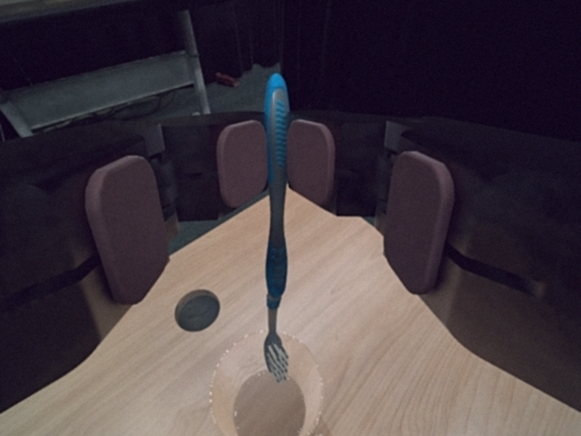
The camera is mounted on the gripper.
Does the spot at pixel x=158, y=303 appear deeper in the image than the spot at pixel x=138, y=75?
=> No.
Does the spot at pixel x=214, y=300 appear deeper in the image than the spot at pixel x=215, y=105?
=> No.
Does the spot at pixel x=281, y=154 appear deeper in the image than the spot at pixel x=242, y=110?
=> No.
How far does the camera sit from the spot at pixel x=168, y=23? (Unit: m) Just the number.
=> 1.67
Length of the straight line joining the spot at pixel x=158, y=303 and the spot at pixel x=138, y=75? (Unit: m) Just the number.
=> 1.35
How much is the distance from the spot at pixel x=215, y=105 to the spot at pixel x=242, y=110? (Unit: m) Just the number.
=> 0.17
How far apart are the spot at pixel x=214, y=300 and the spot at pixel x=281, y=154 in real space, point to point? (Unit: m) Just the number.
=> 0.28
